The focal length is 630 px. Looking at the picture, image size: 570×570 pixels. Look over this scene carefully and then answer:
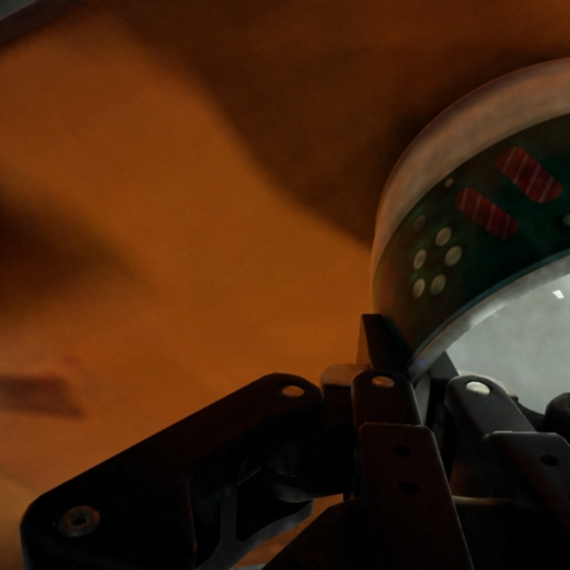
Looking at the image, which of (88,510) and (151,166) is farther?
(151,166)

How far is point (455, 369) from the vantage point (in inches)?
5.51

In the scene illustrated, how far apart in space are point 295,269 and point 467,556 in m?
0.184

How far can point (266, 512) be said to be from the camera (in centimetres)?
12.1

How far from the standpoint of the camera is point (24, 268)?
261 mm

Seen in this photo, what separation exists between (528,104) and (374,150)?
68 mm

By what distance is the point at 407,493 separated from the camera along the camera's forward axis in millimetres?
87

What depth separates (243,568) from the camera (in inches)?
59.88

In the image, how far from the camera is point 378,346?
0.148 meters

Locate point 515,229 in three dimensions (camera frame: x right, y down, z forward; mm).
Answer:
(47, -11, 129)

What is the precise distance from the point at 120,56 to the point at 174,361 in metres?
0.152

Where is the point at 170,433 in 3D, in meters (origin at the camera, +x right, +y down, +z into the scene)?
(-0.019, 0.024, 0.104)

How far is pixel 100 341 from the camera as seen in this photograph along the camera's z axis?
293 millimetres

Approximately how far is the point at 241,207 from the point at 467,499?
0.156 m

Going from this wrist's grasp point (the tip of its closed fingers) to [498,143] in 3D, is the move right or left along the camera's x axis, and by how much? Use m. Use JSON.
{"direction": "right", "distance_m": 0.021}

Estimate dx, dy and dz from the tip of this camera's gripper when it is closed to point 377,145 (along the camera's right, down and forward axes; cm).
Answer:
(0.2, -6.4, 4.1)

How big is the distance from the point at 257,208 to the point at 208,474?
0.482 ft

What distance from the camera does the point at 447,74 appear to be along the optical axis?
0.194m

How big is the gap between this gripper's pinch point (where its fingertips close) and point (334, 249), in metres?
0.082

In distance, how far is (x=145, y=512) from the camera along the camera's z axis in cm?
8.6

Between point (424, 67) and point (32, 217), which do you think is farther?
point (32, 217)

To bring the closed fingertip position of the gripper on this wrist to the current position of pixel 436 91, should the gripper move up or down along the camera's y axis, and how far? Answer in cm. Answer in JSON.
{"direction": "up", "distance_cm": 7.8}

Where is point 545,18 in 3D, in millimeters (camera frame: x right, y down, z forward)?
(75, -76, 181)

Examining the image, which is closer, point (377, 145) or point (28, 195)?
point (377, 145)

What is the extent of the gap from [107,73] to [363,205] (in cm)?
9.7

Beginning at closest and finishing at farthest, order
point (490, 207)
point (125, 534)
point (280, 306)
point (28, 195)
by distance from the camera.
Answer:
point (125, 534)
point (490, 207)
point (28, 195)
point (280, 306)

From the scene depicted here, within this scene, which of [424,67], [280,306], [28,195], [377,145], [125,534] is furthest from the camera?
[280,306]
